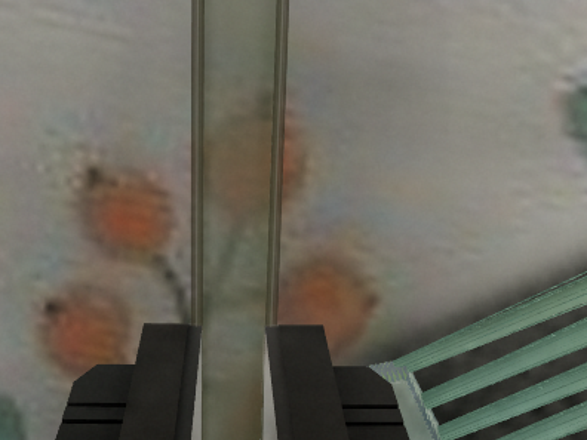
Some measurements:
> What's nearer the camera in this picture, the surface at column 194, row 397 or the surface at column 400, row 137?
surface at column 194, row 397
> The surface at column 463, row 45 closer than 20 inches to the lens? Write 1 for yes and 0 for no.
1
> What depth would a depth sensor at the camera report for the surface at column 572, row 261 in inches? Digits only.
9.3
